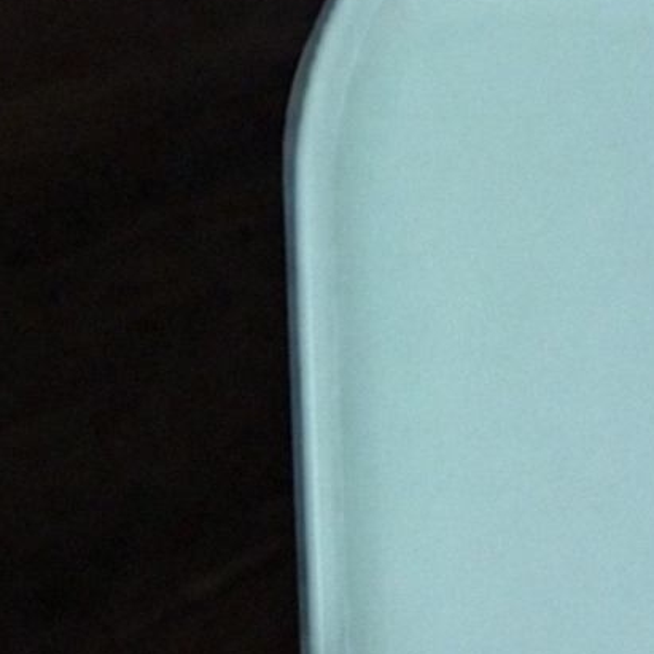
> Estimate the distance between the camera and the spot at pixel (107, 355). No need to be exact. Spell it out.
Nineteen centimetres.
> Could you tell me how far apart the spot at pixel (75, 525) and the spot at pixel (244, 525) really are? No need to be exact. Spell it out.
Three centimetres.
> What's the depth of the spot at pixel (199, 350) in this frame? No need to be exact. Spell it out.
Twenty centimetres.
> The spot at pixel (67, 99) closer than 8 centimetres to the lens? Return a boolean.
False
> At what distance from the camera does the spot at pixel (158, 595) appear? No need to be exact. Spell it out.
Twenty centimetres.
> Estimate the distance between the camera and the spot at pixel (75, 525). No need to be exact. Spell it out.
Nineteen centimetres.
